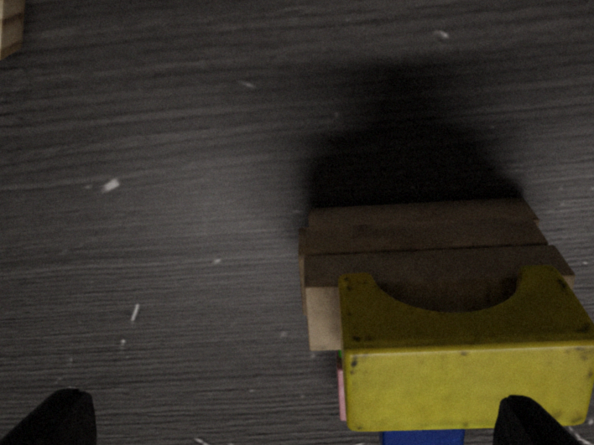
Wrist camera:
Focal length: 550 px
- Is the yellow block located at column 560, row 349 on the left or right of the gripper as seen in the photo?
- Right.
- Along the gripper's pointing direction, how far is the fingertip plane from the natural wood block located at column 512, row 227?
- 8.2 centimeters.
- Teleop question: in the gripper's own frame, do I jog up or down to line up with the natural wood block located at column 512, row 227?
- Down.
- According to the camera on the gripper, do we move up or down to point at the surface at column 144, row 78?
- Up.
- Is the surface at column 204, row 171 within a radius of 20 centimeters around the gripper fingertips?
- Yes.
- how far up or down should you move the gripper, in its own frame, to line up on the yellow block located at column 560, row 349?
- Down by 1.3 centimeters.
